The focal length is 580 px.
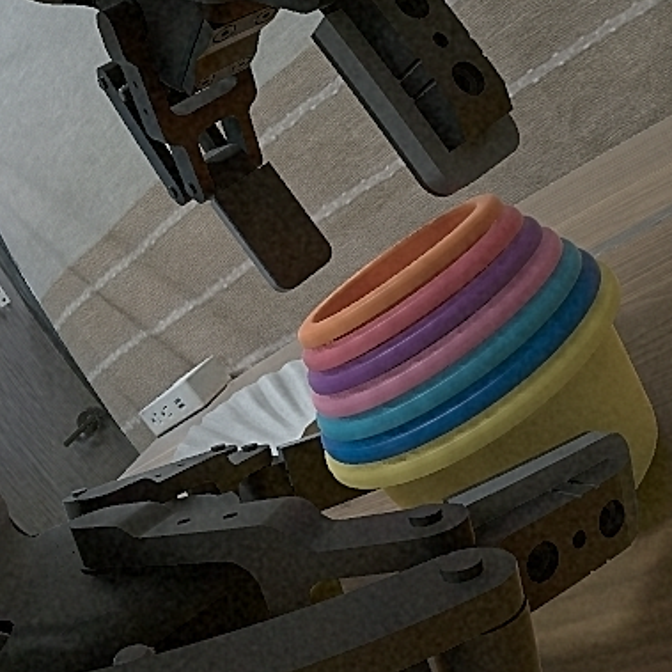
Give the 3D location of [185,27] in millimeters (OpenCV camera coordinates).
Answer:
(-37, -71, 120)

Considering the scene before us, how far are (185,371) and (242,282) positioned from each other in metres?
0.211

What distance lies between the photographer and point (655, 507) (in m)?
0.112

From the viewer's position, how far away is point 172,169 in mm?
185

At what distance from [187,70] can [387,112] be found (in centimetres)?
7.1

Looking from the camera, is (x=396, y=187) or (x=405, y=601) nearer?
(x=405, y=601)

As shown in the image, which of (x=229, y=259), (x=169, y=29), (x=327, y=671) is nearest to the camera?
(x=327, y=671)

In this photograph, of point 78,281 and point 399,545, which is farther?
point 78,281

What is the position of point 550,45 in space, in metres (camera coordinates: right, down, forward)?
(0.195, -0.277, 0.475)

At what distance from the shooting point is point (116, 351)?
36.16 inches

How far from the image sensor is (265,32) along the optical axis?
1.934 ft

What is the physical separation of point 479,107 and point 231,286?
68.3 centimetres

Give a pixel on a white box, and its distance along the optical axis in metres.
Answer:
(169,410), 0.786 metres

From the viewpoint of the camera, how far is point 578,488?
0.275ft

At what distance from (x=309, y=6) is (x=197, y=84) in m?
0.062

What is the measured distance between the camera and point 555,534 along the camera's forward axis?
7.9cm

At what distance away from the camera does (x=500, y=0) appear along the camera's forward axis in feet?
1.556

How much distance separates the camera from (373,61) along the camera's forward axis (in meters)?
0.089
